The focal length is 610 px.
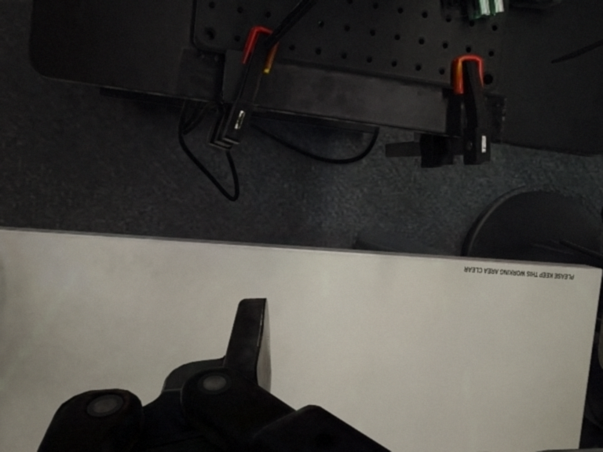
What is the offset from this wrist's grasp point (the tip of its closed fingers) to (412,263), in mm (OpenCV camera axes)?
(98, 22, 556)

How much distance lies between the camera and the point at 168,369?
2.211 ft

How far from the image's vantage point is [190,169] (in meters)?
1.38

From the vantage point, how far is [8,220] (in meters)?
1.31

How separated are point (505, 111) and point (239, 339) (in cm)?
57.2

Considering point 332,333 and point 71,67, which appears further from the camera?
point 332,333

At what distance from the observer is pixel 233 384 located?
109mm

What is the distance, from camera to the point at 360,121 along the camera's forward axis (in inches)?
23.71

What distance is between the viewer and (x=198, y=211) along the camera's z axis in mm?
1392

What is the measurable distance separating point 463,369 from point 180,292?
1.167 feet

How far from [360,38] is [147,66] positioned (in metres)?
0.20

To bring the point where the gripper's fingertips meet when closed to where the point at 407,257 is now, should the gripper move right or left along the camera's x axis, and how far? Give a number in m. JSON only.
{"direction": "right", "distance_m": 0.092}

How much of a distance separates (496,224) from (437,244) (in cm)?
15.3

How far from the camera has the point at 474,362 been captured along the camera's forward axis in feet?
2.48

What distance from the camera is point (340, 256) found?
2.310ft

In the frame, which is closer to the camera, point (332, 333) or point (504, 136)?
point (504, 136)

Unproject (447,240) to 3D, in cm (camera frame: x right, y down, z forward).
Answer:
(36.3, 3.6, 153.3)

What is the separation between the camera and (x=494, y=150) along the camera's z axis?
5.040 ft

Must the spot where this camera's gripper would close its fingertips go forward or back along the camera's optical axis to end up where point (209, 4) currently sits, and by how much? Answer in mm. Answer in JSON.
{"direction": "forward", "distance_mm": 385}

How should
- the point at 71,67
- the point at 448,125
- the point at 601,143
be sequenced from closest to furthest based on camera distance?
the point at 71,67 < the point at 448,125 < the point at 601,143

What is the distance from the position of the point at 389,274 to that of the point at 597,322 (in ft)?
2.34

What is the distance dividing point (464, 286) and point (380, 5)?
0.35m

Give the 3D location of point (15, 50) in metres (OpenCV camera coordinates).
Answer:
(-0.594, -0.364, 1.277)

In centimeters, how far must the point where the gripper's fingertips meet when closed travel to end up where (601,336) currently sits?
4.5

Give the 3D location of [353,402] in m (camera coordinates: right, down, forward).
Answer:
(0.062, 0.208, 0.726)

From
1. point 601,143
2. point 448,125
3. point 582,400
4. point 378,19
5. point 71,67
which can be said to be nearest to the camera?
point 71,67

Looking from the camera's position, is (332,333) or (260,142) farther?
(260,142)
